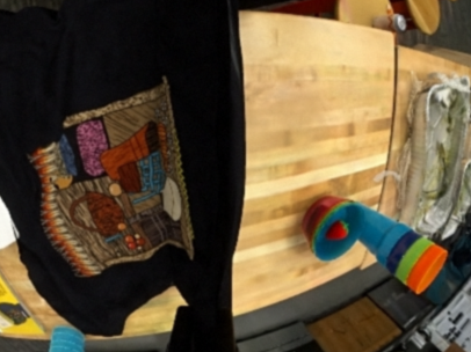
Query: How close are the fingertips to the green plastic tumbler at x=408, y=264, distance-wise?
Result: around 40.5 cm
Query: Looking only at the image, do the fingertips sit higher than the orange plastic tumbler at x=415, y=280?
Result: no
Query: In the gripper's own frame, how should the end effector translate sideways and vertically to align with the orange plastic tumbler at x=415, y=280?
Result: right 31.8 cm, then down 16.0 cm
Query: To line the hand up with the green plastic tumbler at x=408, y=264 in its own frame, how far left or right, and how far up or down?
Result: right 31.3 cm, then down 13.9 cm
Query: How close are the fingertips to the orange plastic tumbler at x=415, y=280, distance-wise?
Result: around 40.6 cm
